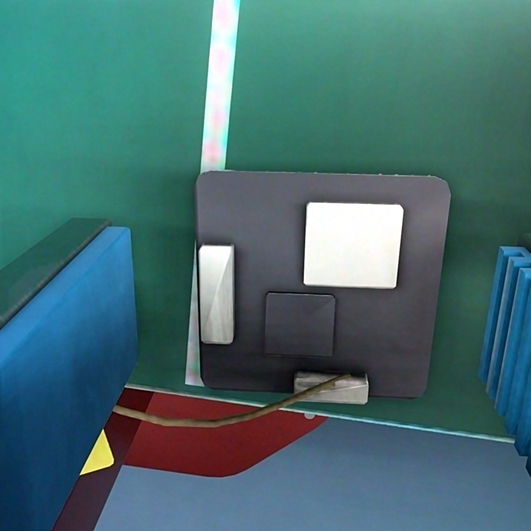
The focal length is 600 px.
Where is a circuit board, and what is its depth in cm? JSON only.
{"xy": [274, 264], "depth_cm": 9.3}
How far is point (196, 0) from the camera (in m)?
0.105
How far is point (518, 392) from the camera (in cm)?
7.2
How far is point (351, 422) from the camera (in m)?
1.071
